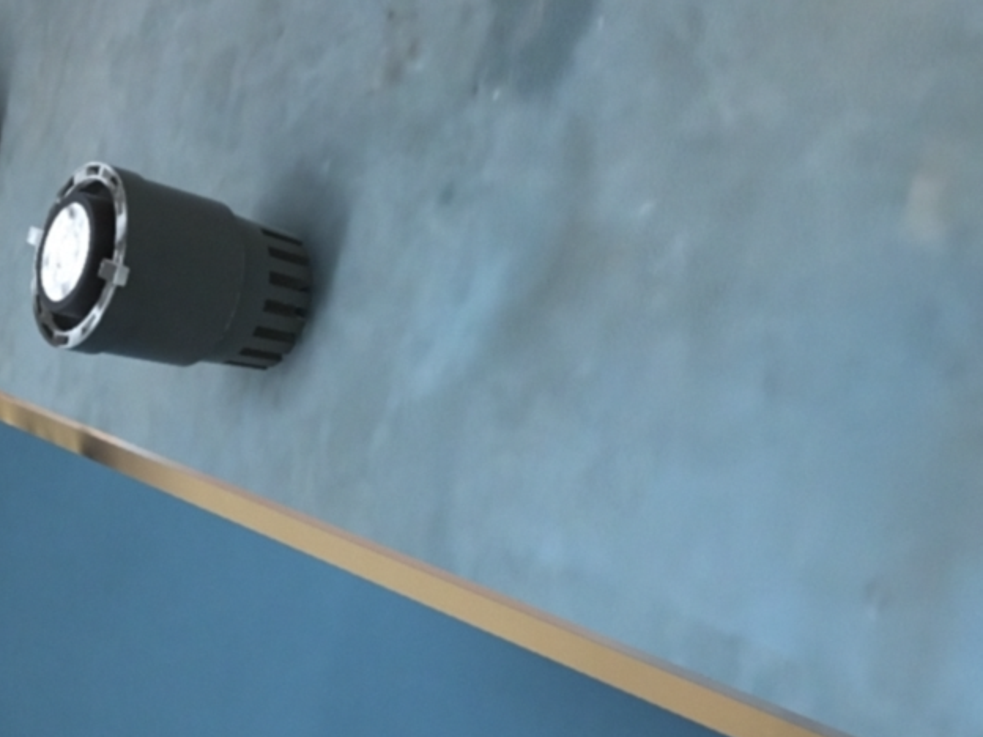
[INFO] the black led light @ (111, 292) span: 9.5 cm
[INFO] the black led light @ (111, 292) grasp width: 5.8 cm
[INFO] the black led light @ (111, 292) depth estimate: 68.5 cm
